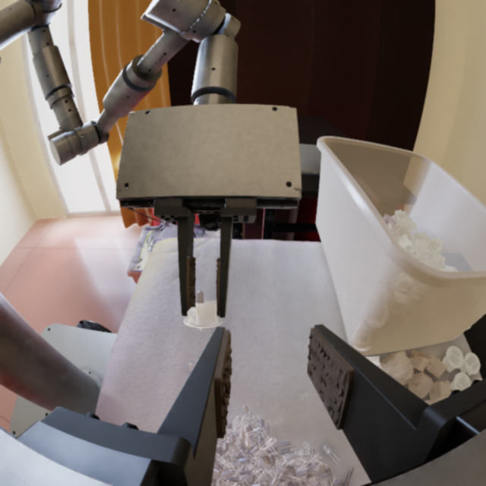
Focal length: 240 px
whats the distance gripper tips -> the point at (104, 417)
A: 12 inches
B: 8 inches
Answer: B
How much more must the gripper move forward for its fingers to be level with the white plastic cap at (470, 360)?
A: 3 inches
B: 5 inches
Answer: A
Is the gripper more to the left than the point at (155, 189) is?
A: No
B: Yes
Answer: A
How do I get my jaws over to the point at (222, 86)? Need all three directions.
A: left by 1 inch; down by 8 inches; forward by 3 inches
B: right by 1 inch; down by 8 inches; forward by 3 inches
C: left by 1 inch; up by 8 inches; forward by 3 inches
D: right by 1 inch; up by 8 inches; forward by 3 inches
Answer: C
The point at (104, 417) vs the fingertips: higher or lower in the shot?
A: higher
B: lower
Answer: B
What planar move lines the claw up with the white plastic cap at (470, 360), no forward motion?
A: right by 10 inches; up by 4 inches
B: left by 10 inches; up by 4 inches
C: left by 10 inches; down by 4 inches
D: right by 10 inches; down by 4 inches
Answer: D
